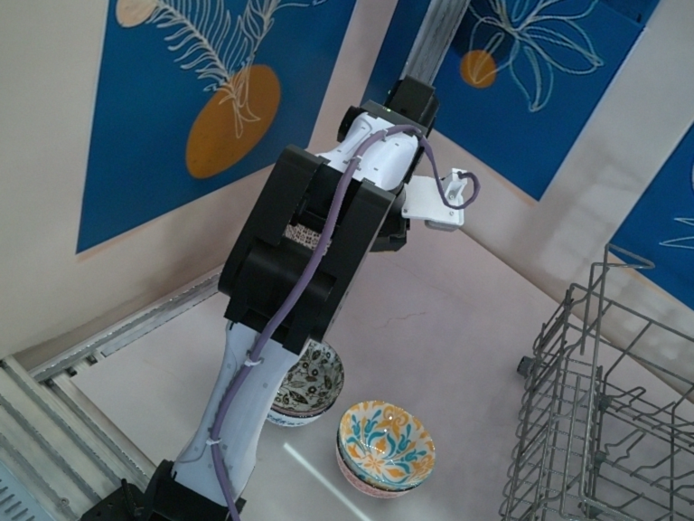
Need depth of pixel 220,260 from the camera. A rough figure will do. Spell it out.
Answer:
one hundred twenty-five centimetres
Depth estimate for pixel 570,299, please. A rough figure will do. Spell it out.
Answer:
one hundred eleven centimetres
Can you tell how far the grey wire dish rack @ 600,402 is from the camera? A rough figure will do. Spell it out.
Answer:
one hundred sixteen centimetres
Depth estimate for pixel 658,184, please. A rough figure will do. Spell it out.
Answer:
one hundred twenty-one centimetres
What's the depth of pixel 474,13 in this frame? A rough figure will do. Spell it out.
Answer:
one hundred twenty-eight centimetres
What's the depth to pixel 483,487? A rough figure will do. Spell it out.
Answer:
one hundred five centimetres
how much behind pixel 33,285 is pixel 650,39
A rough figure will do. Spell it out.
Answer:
twenty-one centimetres
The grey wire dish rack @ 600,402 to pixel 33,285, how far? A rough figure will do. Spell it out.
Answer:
seventy-six centimetres
